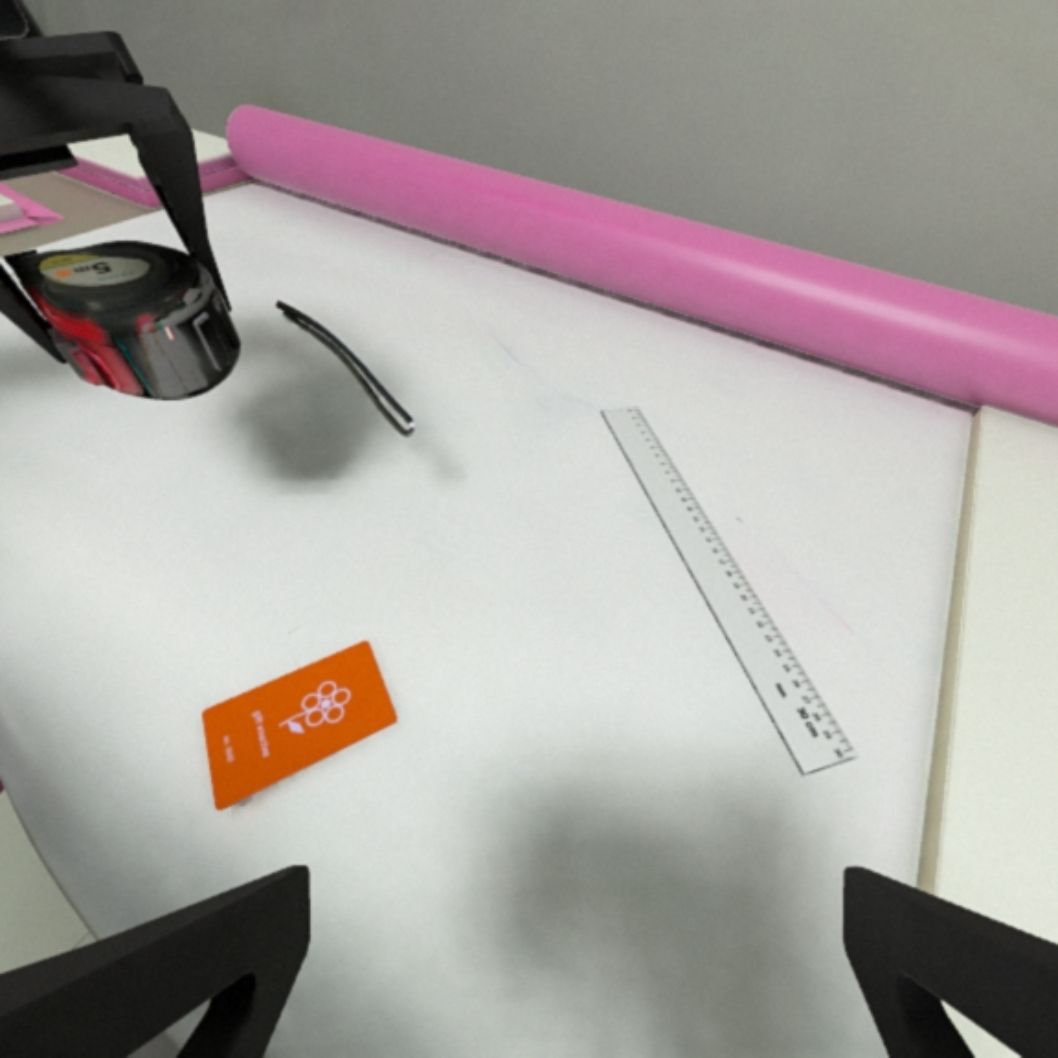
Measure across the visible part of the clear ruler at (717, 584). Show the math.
Real span ≈ 30.5 cm
Opposite edges: (608, 409), (831, 767)
Span in the image = √((831 − 608)² + (767 − 409)²) = 422 px
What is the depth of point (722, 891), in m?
0.234
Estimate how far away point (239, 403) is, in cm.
43.3
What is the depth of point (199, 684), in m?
0.282
